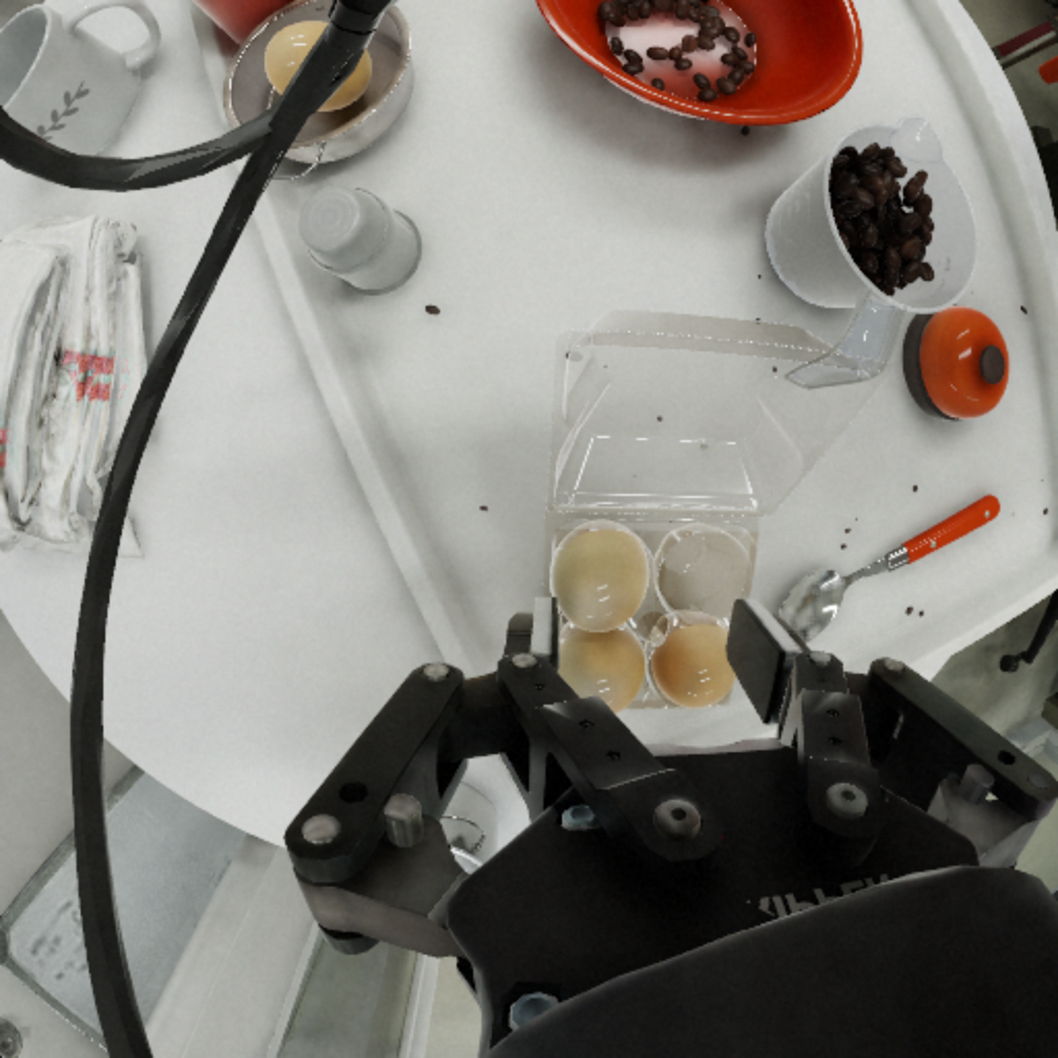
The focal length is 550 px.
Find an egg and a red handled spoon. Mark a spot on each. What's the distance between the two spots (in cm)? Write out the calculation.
Egg: at (581, 575), depth ≈ 22.7 cm
Red handled spoon: at (815, 614), depth ≈ 29.3 cm
Gap in the image plane ≈ 15.1 cm
Depth gap = 29.3 - 22.7 = 6.6 cm
Total distance = √(gap in the image plane² + depth gap²) = √(15.1² + 6.6²) = 16.5 cm
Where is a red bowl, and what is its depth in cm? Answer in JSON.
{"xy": [825, 60], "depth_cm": 17.5}
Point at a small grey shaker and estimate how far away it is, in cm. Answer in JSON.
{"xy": [366, 236], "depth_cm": 18.7}
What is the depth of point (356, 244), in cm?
18.6
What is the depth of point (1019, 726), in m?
1.204
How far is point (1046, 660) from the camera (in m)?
1.134
